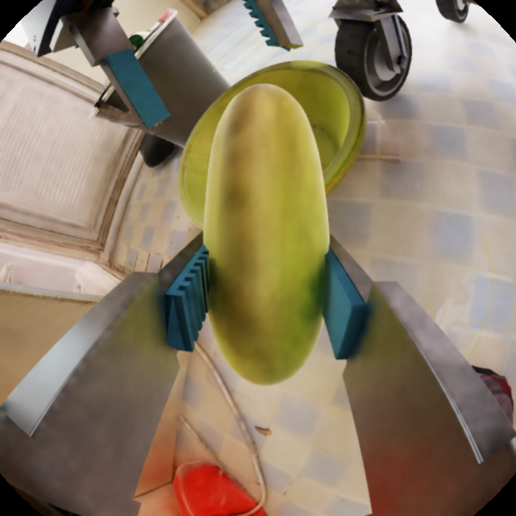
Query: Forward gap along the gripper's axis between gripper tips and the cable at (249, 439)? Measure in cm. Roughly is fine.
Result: 8
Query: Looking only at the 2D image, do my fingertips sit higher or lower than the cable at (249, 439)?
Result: higher
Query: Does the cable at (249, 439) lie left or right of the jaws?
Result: left
